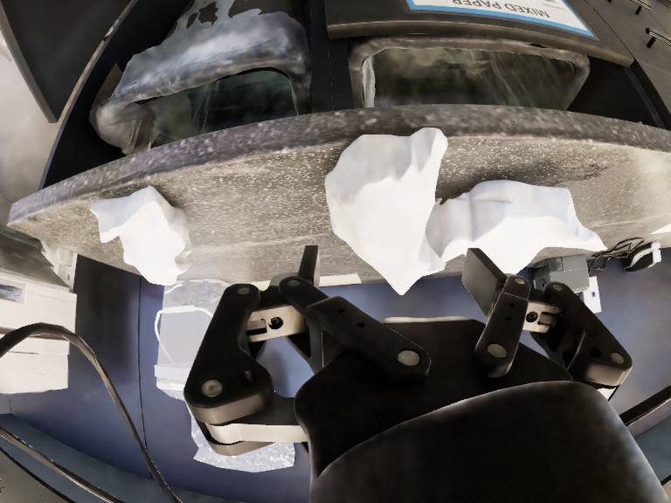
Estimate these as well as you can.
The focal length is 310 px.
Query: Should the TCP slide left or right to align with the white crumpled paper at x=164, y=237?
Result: It's left for the white crumpled paper at x=164, y=237.
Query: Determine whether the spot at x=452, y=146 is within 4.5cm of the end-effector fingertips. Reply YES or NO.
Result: NO
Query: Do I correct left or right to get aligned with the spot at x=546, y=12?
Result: I'd say right.
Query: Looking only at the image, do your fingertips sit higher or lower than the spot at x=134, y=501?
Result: In the image, the fingertips appear higher than the spot at x=134, y=501.
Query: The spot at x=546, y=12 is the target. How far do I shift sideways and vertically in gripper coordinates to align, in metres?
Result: The gripper should go 0.258m right and 0.264m up.
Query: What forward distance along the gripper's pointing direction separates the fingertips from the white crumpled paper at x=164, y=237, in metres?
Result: Looks like 0.080m.
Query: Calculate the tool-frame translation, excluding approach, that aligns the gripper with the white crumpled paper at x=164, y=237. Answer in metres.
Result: Move the gripper 0.191m left and 0.022m down.
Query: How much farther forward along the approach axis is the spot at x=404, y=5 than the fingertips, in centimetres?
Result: 21.4cm from the fingertips.
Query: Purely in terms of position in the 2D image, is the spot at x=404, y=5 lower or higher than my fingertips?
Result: The spot at x=404, y=5 is higher in the 2D image.
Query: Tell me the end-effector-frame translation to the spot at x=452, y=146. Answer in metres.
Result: Move the gripper 0.058m right, 0.057m up and 0.074m forward.
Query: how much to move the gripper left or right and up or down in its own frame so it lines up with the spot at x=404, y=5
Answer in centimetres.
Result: Go 4.8cm right and 22.2cm up.
